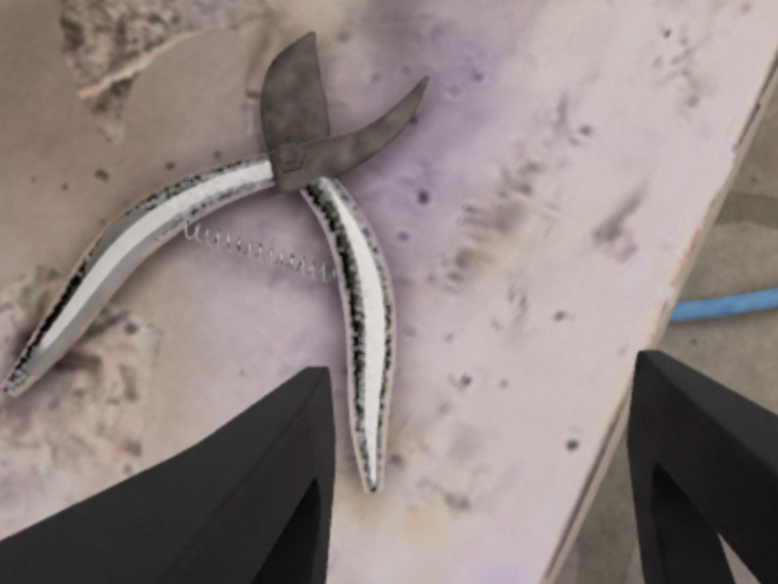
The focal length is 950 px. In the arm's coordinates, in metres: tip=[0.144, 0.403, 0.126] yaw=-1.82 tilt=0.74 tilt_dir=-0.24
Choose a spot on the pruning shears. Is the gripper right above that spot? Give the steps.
Pruning shears: pixel (80, 299)
Going straight down, the gripper lands at: (471, 464)
Offset right in the picture ≈ -0.129 m
Offset up in the picture ≈ 0.053 m
Picture right, in the arm's axes = (cos(yaw), sin(yaw)) = (cos(-1.82), sin(-1.82)) = (-0.247, -0.969)
Picture up, in the arm's axes = (-sin(yaw), cos(yaw)) = (0.969, -0.247)
Move = offset right × picture right + offset up × picture up = -0.129 × (-0.247, -0.969) + 0.053 × (0.969, -0.247) = (0.083, 0.112) m
Target = tip + move = (0.144, 0.403) + (0.083, 0.112) = (0.227, 0.515) m
Length of the move = √(0.083² + 0.112²) = 0.139 m
Lined up (within 0.02 m)? 0.139 ≥ 0.02, so no
